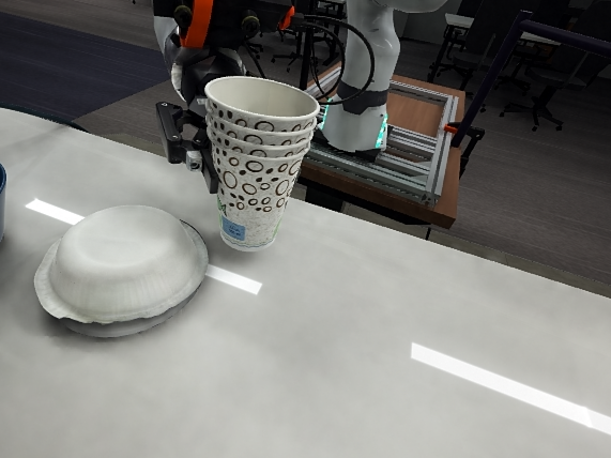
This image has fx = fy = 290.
Pixel [310, 183] sits deeper in the scene than pixel [195, 280], by 0.493 meters.
From the viewpoint of this photo, pixel [168, 8] is 0.259 meters away.
From the lens, pixel [336, 118] is about 0.685 meters away.
Between pixel [266, 137] and pixel [371, 97], the lens is nearest to pixel [266, 137].
Pixel [376, 154] lies at roughly 0.698 meters from the camera.
